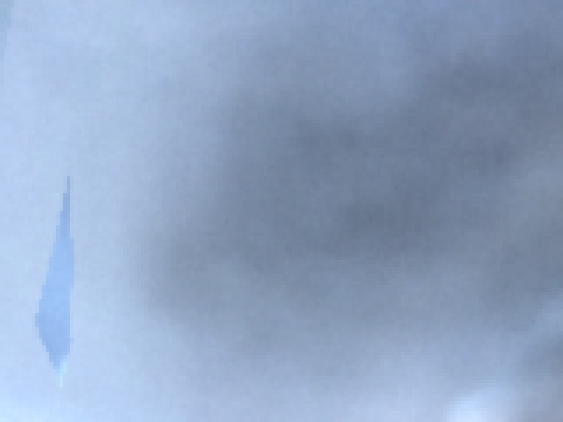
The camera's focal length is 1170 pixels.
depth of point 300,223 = 15.8 cm
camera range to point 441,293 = 16.7 cm
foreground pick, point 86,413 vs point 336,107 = point 336,107
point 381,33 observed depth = 13.6 cm
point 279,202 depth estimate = 15.6 cm
